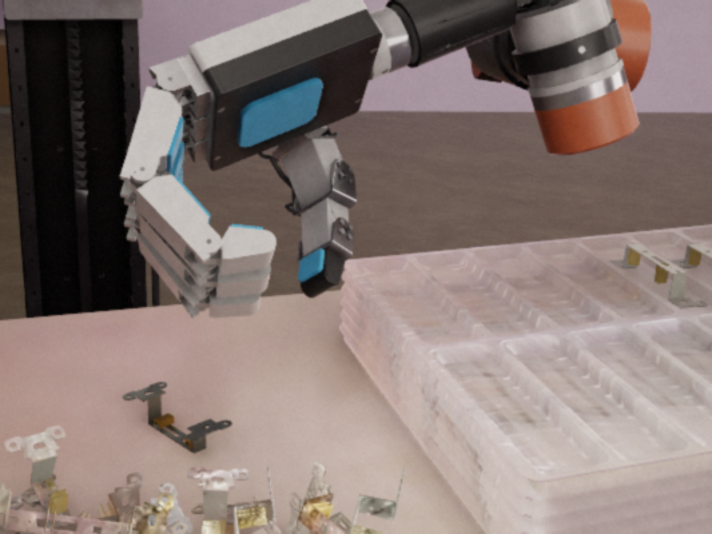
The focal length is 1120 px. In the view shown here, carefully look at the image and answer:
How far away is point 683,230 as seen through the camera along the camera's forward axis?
97.5 cm

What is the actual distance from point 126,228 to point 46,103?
172 mm

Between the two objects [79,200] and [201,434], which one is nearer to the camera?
[201,434]

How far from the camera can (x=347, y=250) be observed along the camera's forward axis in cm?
74.1

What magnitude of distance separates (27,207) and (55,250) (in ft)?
0.268

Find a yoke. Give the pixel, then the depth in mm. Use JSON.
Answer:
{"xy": [43, 457], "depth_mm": 622}

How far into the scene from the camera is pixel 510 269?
89.4 centimetres

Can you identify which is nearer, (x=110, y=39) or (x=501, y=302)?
(x=501, y=302)

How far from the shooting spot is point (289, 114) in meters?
0.709

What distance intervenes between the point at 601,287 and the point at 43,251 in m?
0.725

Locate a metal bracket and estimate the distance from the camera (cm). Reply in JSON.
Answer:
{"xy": [156, 419], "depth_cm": 74.2}

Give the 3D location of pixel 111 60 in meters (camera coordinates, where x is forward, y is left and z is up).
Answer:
(1.268, 0.276, 0.233)

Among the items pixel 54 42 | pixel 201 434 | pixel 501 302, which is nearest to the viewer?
pixel 201 434

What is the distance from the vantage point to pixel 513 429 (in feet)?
2.139

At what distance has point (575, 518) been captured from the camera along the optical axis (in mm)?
604

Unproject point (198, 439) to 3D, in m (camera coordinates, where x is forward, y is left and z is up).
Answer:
(0.698, 0.098, -0.108)

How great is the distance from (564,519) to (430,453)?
13.9cm

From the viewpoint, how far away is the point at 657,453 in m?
0.632

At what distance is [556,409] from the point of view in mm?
661
